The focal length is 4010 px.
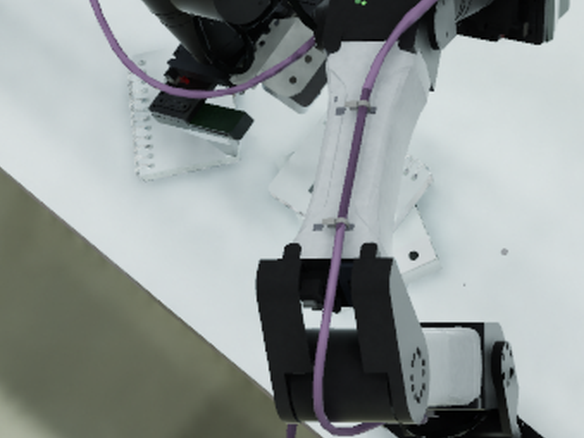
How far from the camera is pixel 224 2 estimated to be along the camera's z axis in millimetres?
2902

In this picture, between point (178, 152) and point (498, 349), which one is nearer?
point (498, 349)

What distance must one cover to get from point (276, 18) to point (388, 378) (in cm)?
49.5

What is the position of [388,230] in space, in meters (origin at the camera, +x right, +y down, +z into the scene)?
(0.063, 0.007, 2.622)

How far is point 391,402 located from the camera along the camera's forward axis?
8.540ft

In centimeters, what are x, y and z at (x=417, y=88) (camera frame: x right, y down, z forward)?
(8.4, -8.7, 268.1)

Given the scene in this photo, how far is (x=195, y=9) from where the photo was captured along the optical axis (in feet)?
9.59

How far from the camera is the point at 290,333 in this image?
2.59 metres

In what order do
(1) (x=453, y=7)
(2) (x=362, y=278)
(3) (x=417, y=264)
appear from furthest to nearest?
(3) (x=417, y=264), (1) (x=453, y=7), (2) (x=362, y=278)

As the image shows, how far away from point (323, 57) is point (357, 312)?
0.43m

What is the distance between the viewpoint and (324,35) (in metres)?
2.69

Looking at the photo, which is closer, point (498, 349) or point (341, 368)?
point (341, 368)

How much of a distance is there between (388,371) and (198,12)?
1.449 ft

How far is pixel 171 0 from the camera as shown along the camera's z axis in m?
2.94

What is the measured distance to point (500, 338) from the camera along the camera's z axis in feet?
9.47

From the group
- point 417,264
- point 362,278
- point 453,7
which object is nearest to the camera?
point 362,278

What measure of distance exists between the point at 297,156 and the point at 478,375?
350mm

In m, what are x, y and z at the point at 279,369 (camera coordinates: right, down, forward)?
(-0.008, 0.098, 2.606)

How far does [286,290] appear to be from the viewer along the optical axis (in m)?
2.58

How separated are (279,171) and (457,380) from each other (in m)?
0.37

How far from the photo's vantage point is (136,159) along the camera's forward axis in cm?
317.1

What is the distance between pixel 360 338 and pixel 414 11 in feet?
0.79

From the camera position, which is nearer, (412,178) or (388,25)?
(388,25)
